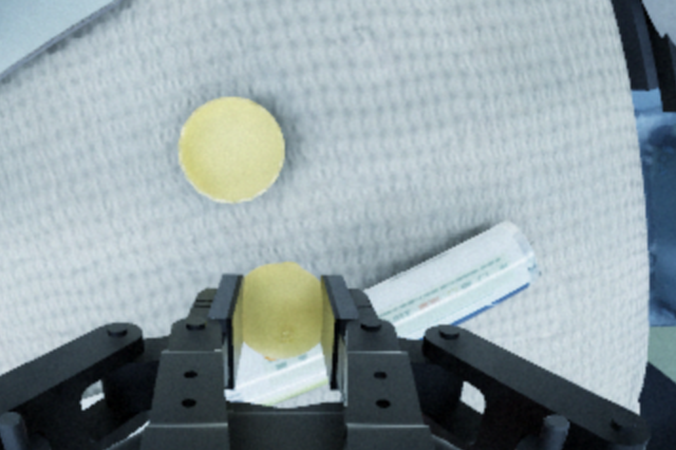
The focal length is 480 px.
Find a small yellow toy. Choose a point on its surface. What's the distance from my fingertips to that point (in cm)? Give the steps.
Where the fingertips would meet: at (282, 310), depth ≈ 14.8 cm
Small yellow toy: at (287, 310), depth ≈ 13.8 cm
Ahead = object depth - fingertip depth = 13.8 - 14.8 = -1.0 cm
Right of the fingertips ≈ 0.1 cm
Down from the fingertips ≈ -0.3 cm
Straight-line distance = √(ahead² + right² + down²) = √((-1.0)² + 0.1² + (-0.3)²) = 1.0 cm
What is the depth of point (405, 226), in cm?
23.2
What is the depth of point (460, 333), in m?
0.103
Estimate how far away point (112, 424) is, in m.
0.096
